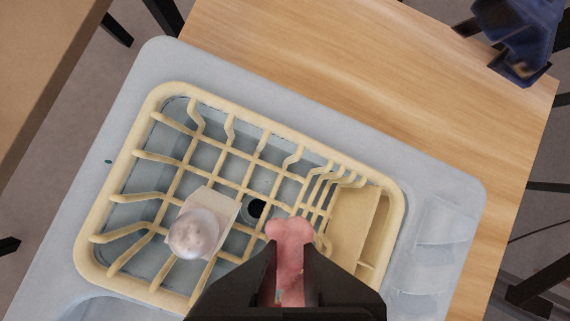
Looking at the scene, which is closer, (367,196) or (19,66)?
(367,196)

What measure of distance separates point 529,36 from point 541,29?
1.2 centimetres

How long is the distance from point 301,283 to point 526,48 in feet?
0.955

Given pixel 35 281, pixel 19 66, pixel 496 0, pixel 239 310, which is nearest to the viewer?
pixel 239 310

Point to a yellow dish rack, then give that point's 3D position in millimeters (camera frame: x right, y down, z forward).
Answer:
[368, 227], at (57, 45, 188)

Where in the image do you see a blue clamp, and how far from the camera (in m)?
(522, 28), 0.232 m

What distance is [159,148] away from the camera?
8.09 inches

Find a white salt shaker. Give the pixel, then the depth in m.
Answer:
[200, 220], 0.154 m

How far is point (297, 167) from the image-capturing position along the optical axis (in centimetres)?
24.3

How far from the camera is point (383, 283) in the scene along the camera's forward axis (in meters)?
0.194

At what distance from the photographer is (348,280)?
11.0cm

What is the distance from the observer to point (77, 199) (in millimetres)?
176

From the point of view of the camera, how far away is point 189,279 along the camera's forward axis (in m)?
0.199

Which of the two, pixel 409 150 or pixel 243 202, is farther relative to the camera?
pixel 243 202

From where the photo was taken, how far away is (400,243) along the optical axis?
7.67 inches

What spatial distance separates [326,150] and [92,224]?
0.147 meters

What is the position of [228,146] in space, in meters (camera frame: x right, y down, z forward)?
(-0.046, -0.012, 0.230)

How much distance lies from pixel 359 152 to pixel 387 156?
0.021 metres

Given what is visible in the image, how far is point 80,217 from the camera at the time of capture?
17.6cm

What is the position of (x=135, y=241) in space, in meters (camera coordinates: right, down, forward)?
(-0.113, 0.060, 0.218)
